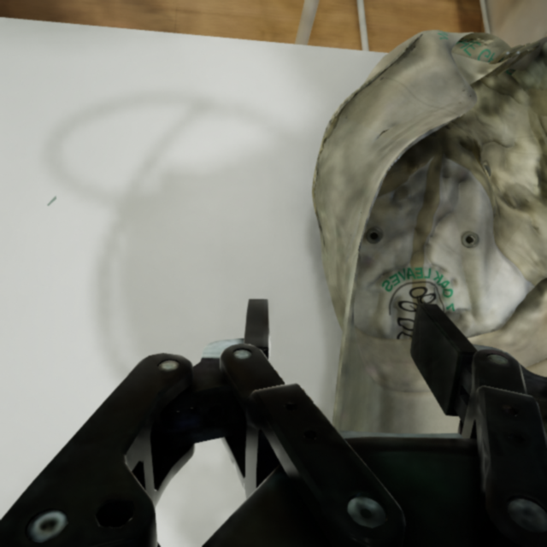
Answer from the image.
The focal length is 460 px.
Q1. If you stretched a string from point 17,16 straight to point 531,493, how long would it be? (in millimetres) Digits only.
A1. 1329

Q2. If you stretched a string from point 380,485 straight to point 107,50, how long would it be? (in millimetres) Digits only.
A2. 274

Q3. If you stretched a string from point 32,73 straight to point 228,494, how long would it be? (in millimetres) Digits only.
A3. 251

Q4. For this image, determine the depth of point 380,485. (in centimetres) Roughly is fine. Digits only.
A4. 8

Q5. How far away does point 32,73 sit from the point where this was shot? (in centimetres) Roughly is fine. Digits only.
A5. 26

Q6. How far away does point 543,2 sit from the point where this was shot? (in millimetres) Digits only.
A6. 780

